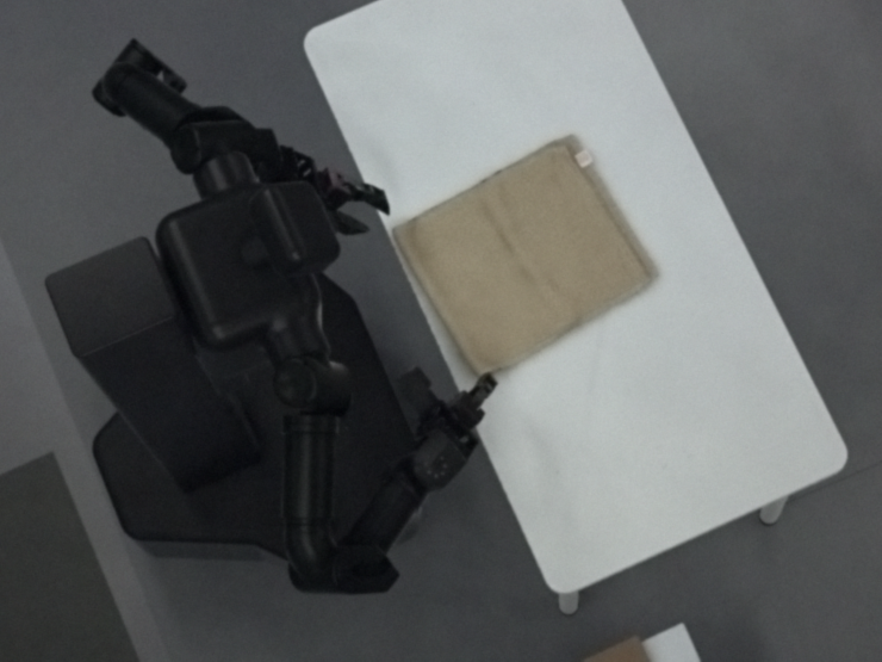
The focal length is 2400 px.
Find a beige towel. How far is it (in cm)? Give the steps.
Pixel: (521, 235)
Opposite edges: (433, 308), (614, 202)
Span in the image = √((614 − 433)² + (308 − 202)²) = 210 px
Actual span ≈ 39.8 cm
Distance from the camera = focal length × actual span / span in the image = 2400 × 39.8 / 210 = 454.9 cm
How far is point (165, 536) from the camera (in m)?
4.86
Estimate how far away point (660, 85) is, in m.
4.60
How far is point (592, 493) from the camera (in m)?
4.37
